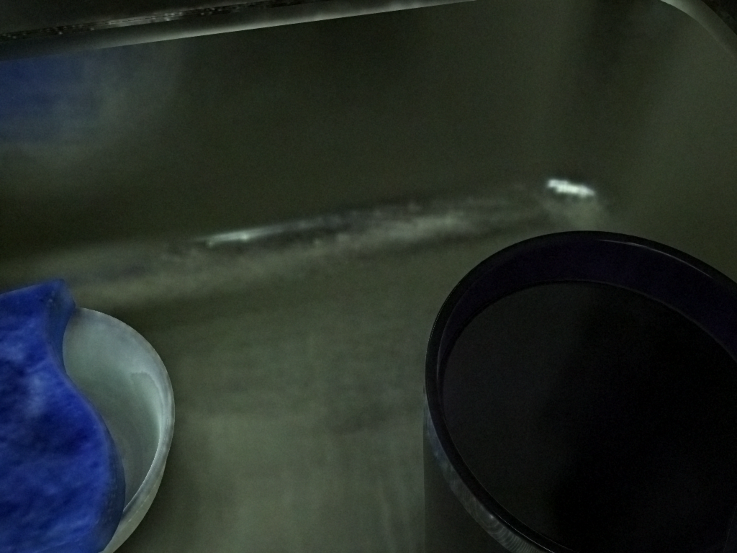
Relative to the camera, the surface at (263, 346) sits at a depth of 35.8 cm.
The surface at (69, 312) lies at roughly 30.4 cm from the camera.
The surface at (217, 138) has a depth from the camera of 33.6 cm.
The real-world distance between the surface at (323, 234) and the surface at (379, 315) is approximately 5.5 cm.
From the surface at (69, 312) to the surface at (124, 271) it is 7.3 cm.
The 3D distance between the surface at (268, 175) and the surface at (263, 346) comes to 8.5 cm.
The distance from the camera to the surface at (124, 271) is 37.5 cm.
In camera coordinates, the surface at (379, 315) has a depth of 36.9 cm.
